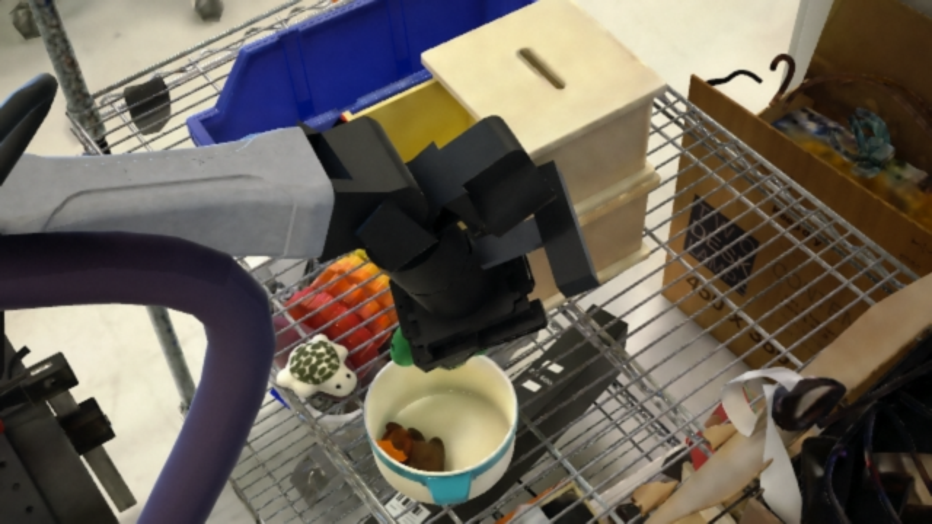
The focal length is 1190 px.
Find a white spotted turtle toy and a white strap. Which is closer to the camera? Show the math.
White spotted turtle toy: at (328, 366), depth ≈ 104.1 cm
White strap: at (779, 495), depth ≈ 75.1 cm
Compare the depths: 75.1 < 104.1
Closer: white strap
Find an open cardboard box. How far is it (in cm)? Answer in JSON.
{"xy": [906, 310], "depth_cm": 92.2}
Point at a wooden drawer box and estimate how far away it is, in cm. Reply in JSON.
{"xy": [609, 227], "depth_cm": 107.6}
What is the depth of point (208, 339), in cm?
34.1
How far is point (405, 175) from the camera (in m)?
0.696
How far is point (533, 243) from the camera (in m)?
0.805
